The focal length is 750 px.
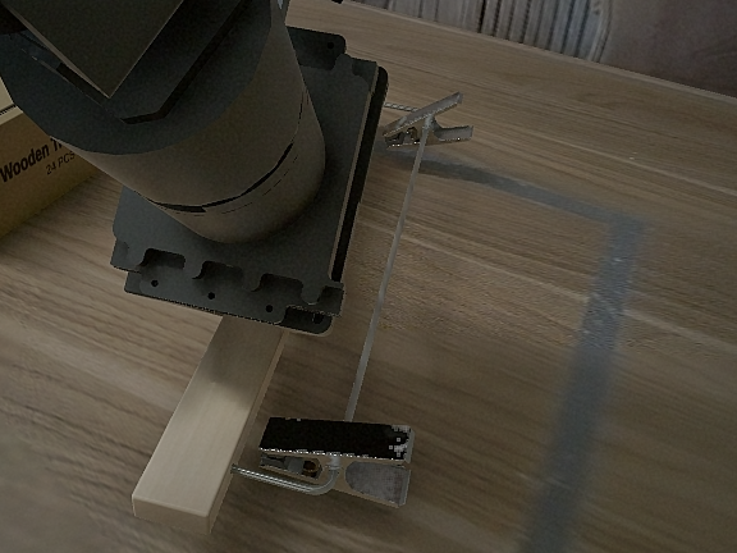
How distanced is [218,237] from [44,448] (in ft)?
0.447

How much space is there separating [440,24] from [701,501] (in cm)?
51.6

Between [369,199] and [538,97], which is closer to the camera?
[369,199]

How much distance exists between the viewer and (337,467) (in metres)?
0.268

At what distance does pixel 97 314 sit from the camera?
0.363m

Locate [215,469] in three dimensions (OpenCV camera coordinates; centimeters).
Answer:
(-5.3, 6.7, 25.8)

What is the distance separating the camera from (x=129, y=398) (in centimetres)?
32.5

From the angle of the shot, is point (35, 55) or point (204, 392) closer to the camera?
point (35, 55)

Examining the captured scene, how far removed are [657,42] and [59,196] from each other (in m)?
0.529

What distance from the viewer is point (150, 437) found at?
1.021 feet

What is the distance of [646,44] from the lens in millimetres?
687

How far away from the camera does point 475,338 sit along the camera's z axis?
0.383m

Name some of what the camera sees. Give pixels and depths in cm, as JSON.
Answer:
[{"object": "long wooden beam", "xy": [215, 439], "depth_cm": 26.8}]

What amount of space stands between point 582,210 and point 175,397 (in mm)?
290

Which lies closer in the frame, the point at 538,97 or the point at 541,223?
the point at 541,223

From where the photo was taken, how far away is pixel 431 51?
0.660 meters

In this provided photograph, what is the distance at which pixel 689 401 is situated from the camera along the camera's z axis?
0.367m

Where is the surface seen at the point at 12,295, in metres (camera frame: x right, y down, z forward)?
(-0.178, 0.009, 0.366)
